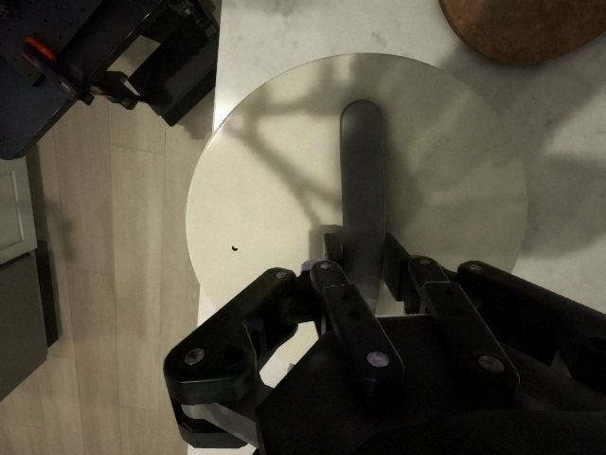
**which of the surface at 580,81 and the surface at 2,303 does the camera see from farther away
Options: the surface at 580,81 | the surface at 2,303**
the surface at 2,303

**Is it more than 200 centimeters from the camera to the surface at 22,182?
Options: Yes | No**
No

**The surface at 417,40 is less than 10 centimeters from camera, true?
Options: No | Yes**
No

